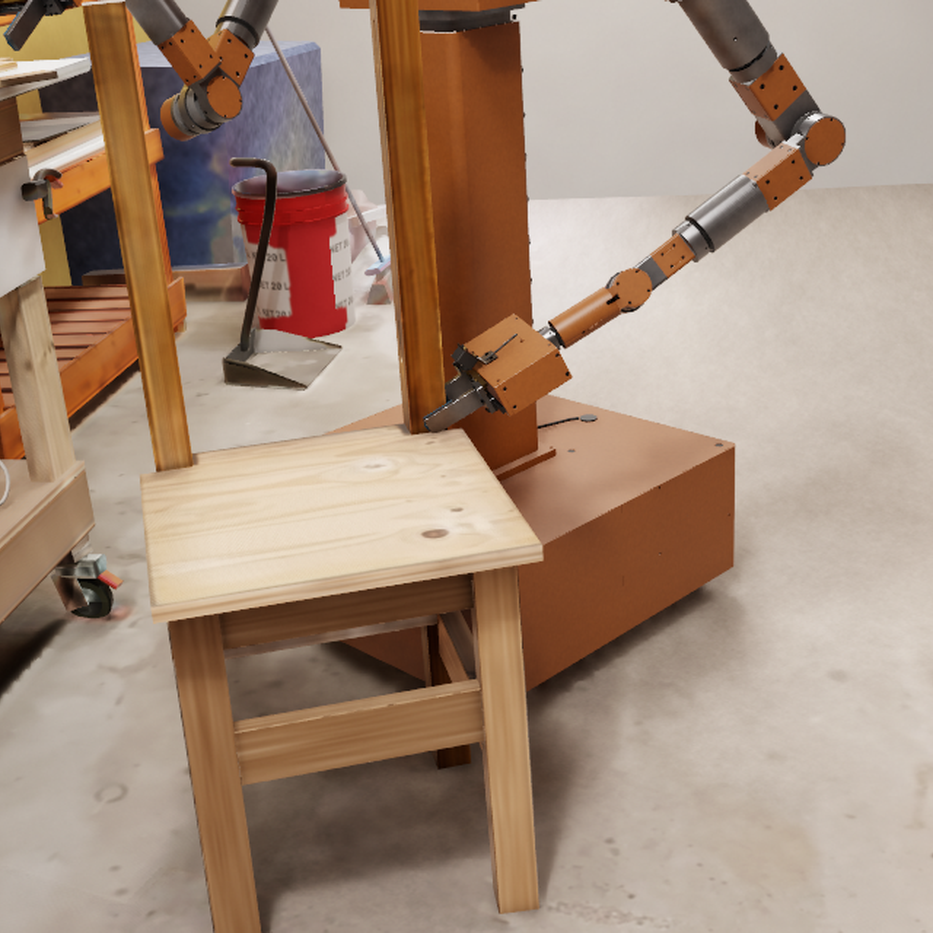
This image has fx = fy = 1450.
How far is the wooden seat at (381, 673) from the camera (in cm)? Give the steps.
Real span ≈ 35.7 cm
Edge pixels: (178, 691), (524, 662)
Span in the image = √((524 - 178)² + (691 - 662)²) = 347 px
Distance from the camera = focal length × real span / span in the image = 1450 × 35.7 / 347 = 149.2 cm
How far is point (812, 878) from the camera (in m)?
1.64
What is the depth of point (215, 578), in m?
1.41
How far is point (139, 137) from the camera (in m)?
1.54
